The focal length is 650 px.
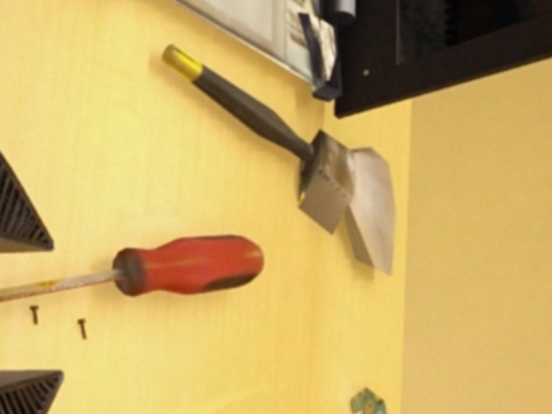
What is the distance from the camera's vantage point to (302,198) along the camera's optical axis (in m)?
0.401

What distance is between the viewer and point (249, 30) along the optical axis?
1.217ft

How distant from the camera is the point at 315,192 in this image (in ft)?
1.323

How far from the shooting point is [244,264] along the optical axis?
31.7 centimetres

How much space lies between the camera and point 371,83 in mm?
416

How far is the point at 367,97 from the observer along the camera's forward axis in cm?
41.5

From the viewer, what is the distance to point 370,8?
431mm

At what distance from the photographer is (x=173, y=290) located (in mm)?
293

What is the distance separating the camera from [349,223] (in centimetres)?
43.5

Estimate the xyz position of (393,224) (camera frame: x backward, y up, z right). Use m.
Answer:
(-0.462, -0.014, 0.084)

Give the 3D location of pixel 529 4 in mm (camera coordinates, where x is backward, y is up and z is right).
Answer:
(-369, 106, 138)

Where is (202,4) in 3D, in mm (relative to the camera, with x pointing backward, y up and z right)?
(-344, 96, -35)
